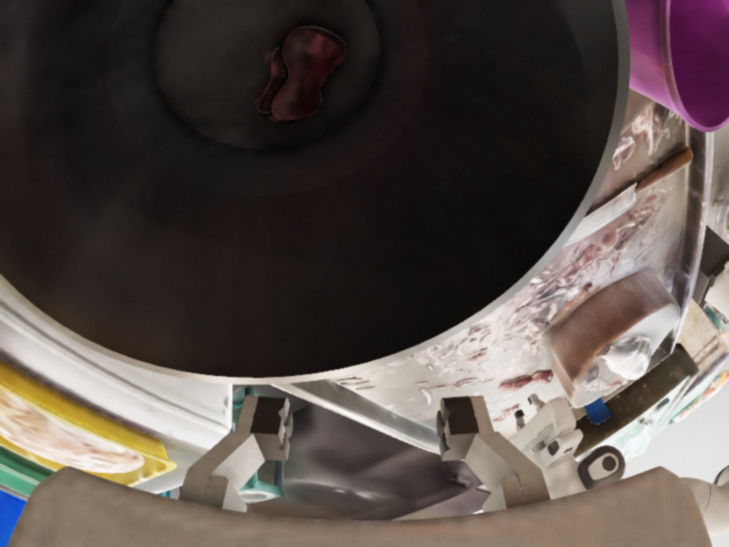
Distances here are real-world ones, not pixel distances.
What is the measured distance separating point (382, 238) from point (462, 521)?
159 mm

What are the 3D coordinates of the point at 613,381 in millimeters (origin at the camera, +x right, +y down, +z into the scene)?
(624, 270, 704)

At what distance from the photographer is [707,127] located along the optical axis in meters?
0.16

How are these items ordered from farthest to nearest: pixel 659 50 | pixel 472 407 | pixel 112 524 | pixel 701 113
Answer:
1. pixel 701 113
2. pixel 659 50
3. pixel 472 407
4. pixel 112 524

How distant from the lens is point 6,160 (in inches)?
3.63

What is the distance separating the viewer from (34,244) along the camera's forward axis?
10.9 cm

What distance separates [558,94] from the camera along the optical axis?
0.12 meters

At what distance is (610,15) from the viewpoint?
0.08m

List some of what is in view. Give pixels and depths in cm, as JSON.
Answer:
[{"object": "round wooden cutting board", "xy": [649, 312], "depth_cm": 51.2}, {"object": "long steel knife", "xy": [665, 170], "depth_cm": 39.4}, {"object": "dark red organ", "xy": [298, 91], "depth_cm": 25.0}]

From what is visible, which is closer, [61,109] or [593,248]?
[61,109]

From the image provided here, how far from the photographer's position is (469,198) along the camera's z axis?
7.03 inches

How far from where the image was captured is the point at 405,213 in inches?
8.13

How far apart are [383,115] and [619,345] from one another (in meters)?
0.61

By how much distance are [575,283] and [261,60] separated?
22.86 inches

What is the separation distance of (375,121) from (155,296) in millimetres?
210

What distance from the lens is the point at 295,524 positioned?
2.66 inches

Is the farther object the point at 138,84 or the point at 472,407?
the point at 138,84

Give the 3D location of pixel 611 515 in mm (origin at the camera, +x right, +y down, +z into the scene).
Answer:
(64, 63, 60)
